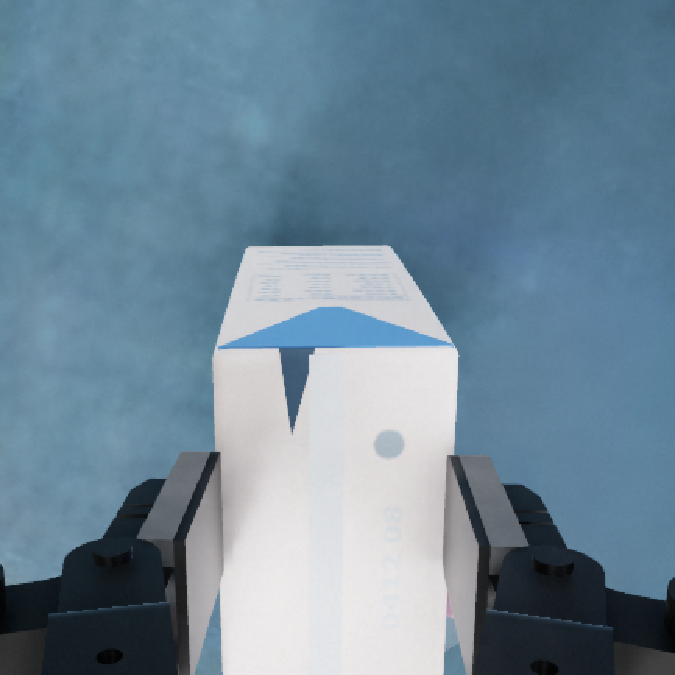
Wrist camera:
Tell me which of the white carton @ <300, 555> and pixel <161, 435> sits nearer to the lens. white carton @ <300, 555>
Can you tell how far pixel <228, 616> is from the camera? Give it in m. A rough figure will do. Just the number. 0.16
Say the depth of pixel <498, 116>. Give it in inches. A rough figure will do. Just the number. 11
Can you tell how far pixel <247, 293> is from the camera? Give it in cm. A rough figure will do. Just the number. 19
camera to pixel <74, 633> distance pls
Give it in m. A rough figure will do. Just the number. 0.09
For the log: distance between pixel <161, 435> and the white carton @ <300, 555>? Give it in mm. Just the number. 144
